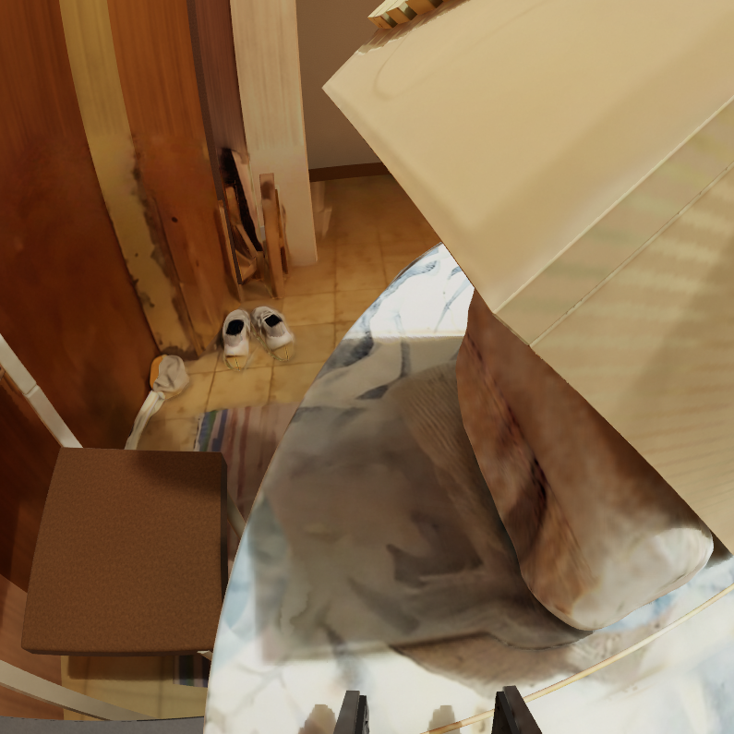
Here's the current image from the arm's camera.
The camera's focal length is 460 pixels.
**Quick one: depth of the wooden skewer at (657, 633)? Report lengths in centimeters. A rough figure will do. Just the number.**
15

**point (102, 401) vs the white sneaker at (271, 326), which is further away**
white sneaker at (271, 326)

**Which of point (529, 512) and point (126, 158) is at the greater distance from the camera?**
point (126, 158)

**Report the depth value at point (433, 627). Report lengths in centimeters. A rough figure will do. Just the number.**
16

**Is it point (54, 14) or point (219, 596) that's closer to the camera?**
point (219, 596)

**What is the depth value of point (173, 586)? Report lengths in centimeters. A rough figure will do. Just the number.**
48

